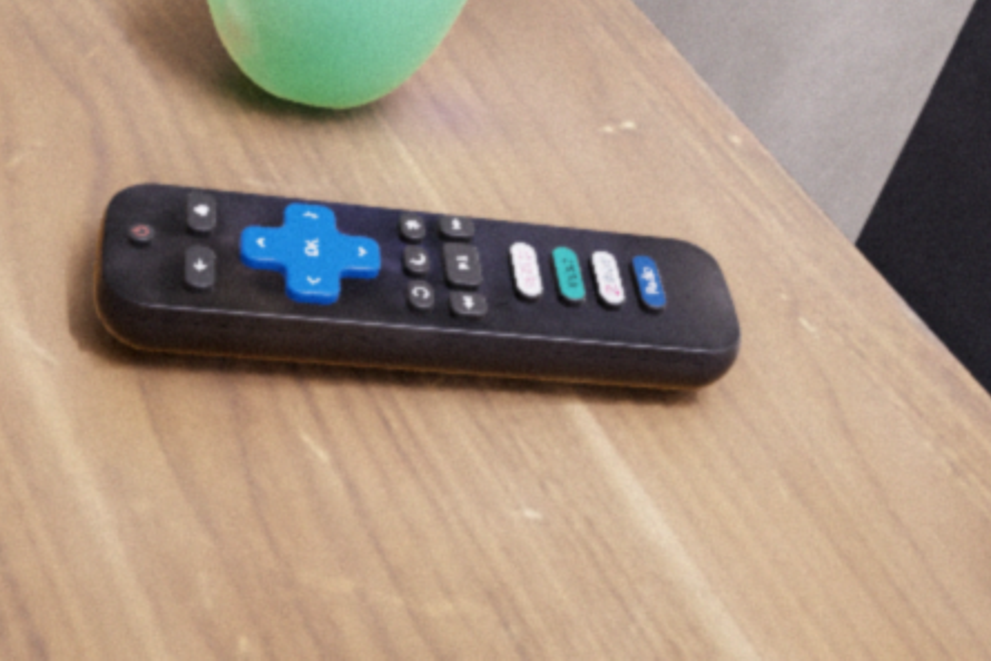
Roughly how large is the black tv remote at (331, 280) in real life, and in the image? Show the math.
True size ≈ 14.0 cm
Opposite edges: (95, 262), (736, 311)
Apparent size = √((736 - 95)² + (311 - 262)²) = 643 px
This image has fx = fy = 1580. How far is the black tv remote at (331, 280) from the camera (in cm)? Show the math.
Depth = focal length · true size / apparent size = 1580 · 14.0 / 643 = 34.4 cm
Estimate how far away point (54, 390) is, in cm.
31.6
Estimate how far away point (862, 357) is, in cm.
39.9
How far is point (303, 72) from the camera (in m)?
0.384
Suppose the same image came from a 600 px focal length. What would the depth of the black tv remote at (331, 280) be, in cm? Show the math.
Depth = focal length · true size / apparent size = 600 · 14.0 / 643 = 13.1 cm
